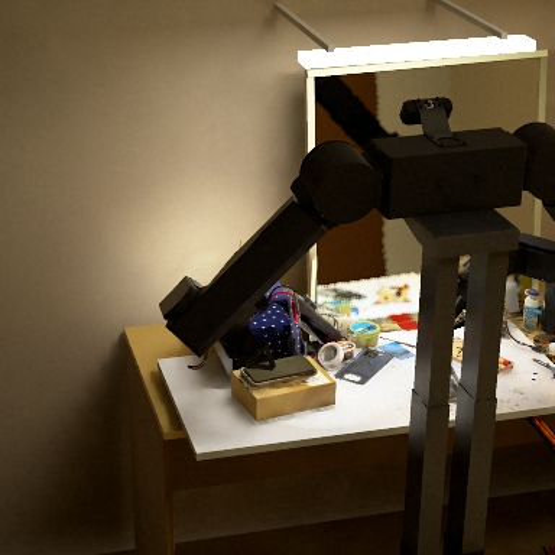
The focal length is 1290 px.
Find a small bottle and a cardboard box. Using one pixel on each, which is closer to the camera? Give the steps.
Small bottle: pixel (534, 317), depth: about 317.9 cm
Cardboard box: pixel (314, 393), depth: about 278.7 cm
Comparison: 278.7 < 317.9
Closer: cardboard box
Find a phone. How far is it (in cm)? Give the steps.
Position in the image: (266, 377)
Edges: (244, 378), (312, 364)
Apparent size = sqrt((312 - 244)^2 + (378 - 364)^2) = 69 px
Actual size: about 15.5 cm
Distance from the camera = focal length * actual size / apparent size = 1290 * 15.5 / 69 = 289.8 cm
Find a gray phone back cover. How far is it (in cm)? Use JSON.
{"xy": [351, 367], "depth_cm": 296.8}
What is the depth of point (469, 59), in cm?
302.7
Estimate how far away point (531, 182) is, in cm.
235.4
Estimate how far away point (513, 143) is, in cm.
230.9
